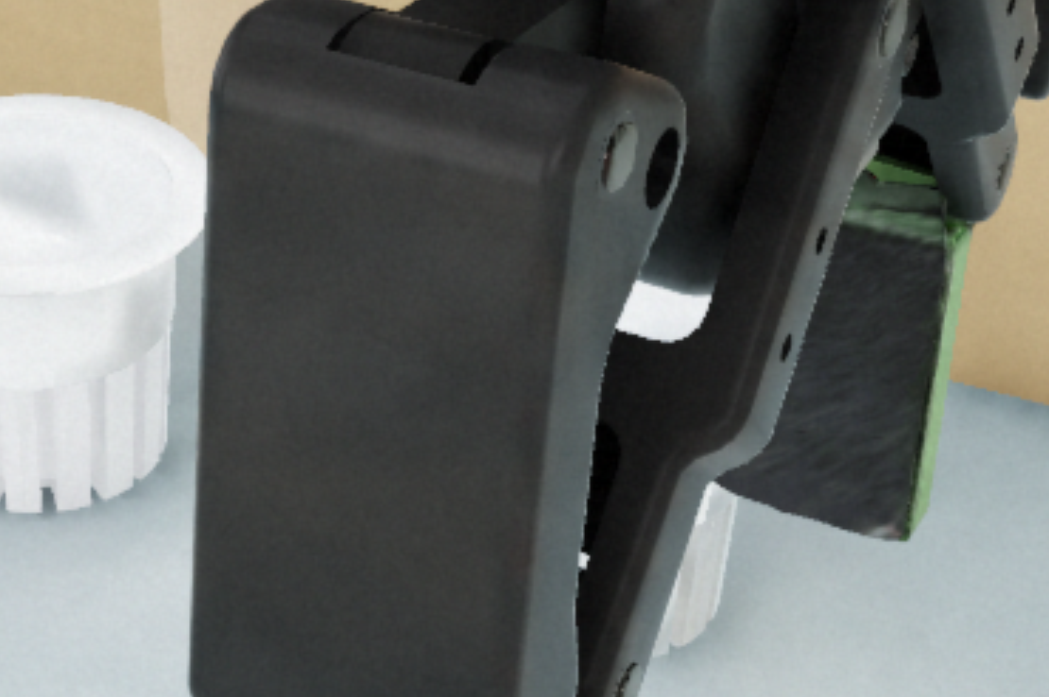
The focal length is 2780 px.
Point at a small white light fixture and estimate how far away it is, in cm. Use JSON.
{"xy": [32, 293], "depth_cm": 46.7}
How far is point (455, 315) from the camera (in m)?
0.186
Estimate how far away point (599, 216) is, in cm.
18.4
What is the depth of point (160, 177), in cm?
50.0
